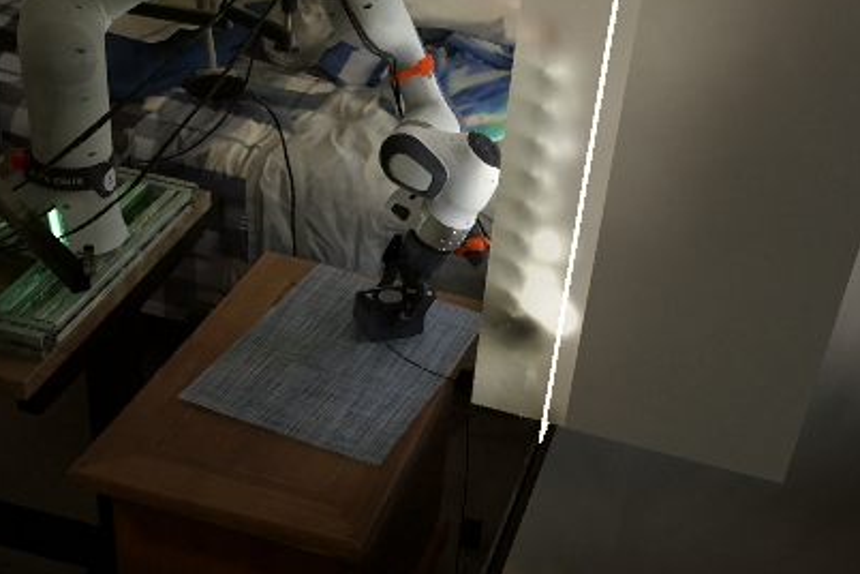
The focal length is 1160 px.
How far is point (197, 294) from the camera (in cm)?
259.4
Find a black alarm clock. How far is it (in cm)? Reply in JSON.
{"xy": [375, 313], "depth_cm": 186.1}
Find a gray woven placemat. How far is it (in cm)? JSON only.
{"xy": [298, 352], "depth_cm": 184.9}
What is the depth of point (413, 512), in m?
2.01
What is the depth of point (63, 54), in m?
1.50
